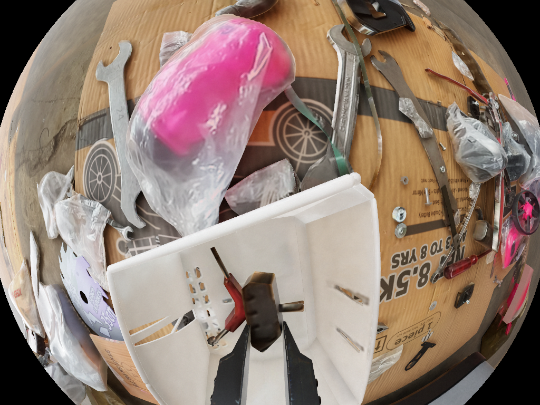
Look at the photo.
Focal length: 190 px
Q: In this photo, does the dark flat wrench at (x=433, y=156) lie less than 40 centimetres from the point the shot was taken from? Answer yes or no.
A: yes
Q: In this photo, does the red handled pliers at (x=430, y=71) lie less than 7.6 centimetres from the point the shot was taken from? Answer yes or no.
A: no
Q: In this photo, does the point at (x=153, y=173) lie less than 9 centimetres from the point the shot was taken from? Answer yes or no.
A: no
Q: In this photo, does the point at (x=314, y=342) lie less than 8 centimetres from the point the shot was taken from? Answer yes or no.
A: no
